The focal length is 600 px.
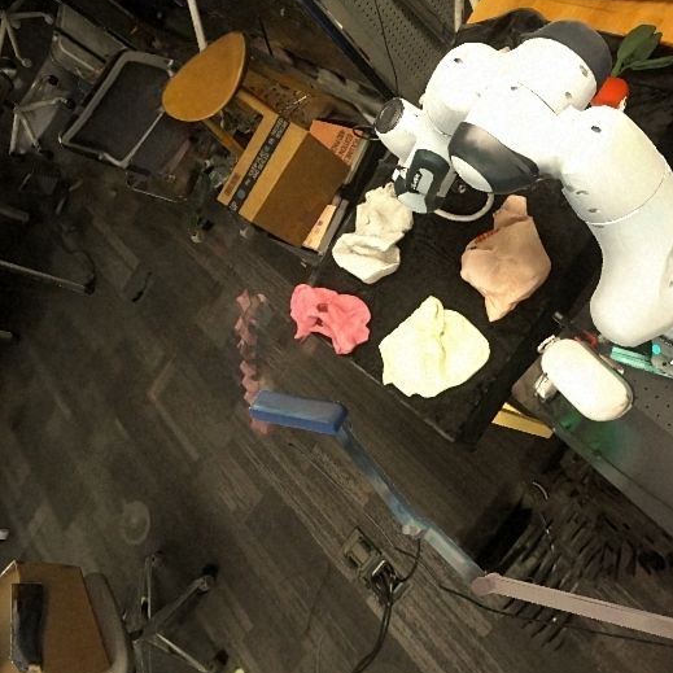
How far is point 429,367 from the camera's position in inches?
55.18

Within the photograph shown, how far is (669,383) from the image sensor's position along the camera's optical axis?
46.12 inches

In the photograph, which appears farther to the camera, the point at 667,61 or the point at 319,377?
the point at 319,377

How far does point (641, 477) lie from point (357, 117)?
2201mm

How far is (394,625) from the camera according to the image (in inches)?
88.23

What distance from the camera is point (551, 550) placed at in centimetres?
200.7

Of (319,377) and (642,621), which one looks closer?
(642,621)

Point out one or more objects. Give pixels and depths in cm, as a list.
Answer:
- cardboard box (293,177): 196.1 cm
- white cloth (370,249): 150.8 cm
- mesh chair (151,135): 290.5 cm
- pink cloth (317,314): 151.7 cm
- pale green cloth (424,359): 139.5 cm
- peach cloth (520,271): 130.4 cm

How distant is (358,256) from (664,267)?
84.5 cm

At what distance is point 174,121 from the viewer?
2.829 meters

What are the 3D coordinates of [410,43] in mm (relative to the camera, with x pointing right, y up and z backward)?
(271, 1075, -2263)

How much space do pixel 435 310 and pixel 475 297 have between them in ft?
0.319

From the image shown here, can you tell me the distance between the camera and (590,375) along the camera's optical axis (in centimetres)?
105.3

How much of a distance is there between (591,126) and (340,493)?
2.025 metres

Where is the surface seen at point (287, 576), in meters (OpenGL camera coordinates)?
(-0.211, -1.026, -2.542)

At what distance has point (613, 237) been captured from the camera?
76.2cm

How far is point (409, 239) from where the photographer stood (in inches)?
60.42
